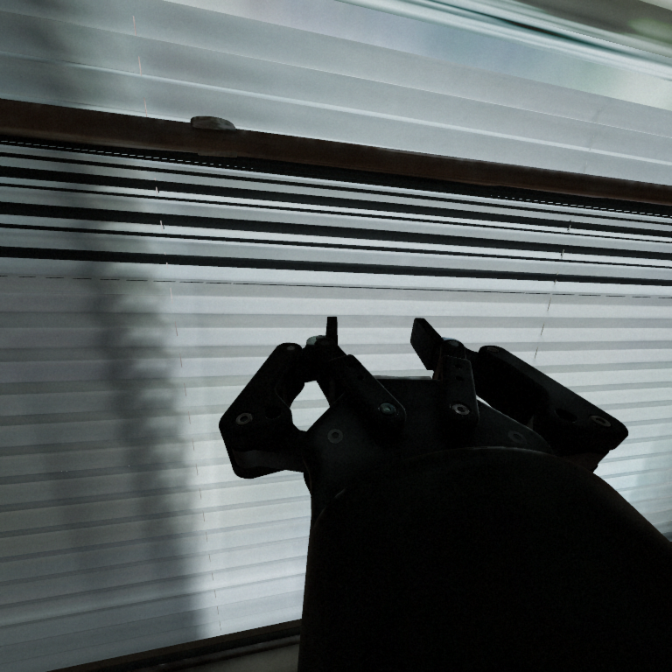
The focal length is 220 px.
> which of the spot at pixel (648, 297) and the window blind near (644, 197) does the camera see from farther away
I'd go with the spot at pixel (648, 297).
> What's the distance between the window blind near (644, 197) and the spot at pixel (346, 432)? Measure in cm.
44.6 centimeters or so.
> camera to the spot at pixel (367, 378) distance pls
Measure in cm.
Around 8.8 centimeters.
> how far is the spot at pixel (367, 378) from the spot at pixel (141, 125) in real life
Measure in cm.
About 26.1 centimeters, straight-line.
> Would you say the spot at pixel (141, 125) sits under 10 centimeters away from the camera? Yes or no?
no
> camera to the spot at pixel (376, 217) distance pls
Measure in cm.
The spot at pixel (376, 217) sits about 22.3 centimeters away.
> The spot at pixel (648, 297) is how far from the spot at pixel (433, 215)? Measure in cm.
Just about 34.3 centimeters.
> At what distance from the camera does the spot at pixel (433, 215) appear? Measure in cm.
The camera is 24.0 centimeters from the spot at pixel (433, 215).
